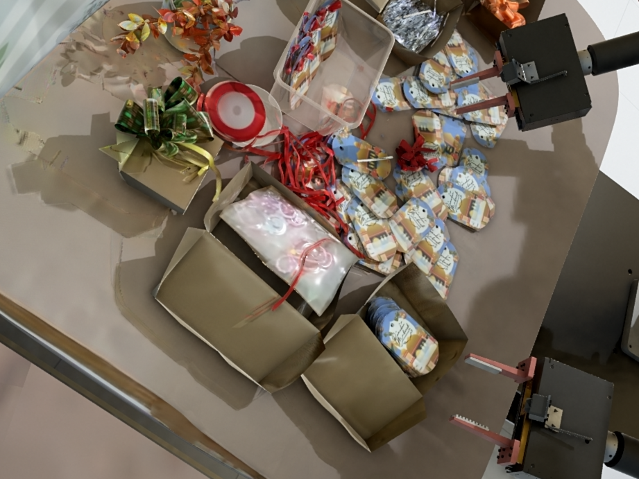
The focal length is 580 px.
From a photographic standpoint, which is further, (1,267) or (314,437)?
(314,437)

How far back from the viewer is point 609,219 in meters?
1.297

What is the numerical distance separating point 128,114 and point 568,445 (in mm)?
632

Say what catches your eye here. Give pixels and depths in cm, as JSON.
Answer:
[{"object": "silver foil twist ties", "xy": [416, 24], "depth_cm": 99.6}, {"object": "gift tag", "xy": [301, 84], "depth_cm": 83.6}]

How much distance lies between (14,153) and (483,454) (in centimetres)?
76.1

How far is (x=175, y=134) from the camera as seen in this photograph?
0.650 metres

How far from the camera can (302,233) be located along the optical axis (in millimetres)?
781

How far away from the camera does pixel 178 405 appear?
695 mm

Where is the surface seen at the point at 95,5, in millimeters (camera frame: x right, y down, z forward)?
(-294, -307, 753)

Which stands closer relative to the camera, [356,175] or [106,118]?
[106,118]

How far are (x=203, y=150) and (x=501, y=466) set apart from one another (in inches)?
43.63

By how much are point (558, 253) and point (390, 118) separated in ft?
1.276

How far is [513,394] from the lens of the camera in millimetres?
929

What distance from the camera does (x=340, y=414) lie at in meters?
0.783

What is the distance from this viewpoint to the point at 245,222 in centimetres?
74.0

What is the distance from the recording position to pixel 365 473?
2.576ft

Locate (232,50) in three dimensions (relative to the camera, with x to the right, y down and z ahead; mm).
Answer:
(-126, -273, 840)

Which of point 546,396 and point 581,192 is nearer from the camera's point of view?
point 546,396
